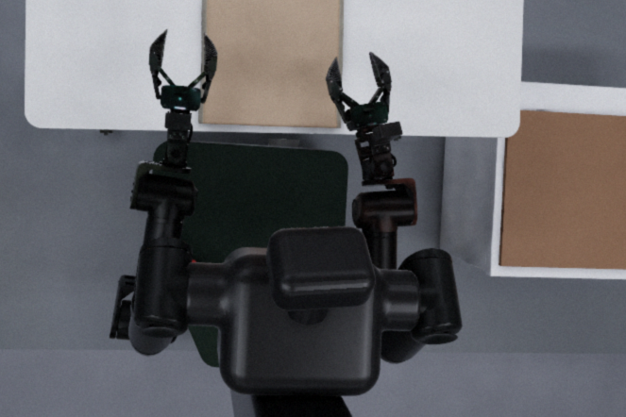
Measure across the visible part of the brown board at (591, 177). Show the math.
Actual span ~ 47.3 cm
Endpoints: (587, 268), (595, 114)
Apparent span = sqrt((595 - 587)**2 + (268 - 114)**2) = 154 px
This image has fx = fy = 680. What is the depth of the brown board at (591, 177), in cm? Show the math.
Depth = focal length * actual span / apparent span = 680 * 47.3 / 154 = 208.9 cm
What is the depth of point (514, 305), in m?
2.539
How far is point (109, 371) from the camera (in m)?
2.347
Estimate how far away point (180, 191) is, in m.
1.354
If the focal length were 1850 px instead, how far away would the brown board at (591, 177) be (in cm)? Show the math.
Depth = focal length * actual span / apparent span = 1850 * 47.3 / 154 = 568.2 cm
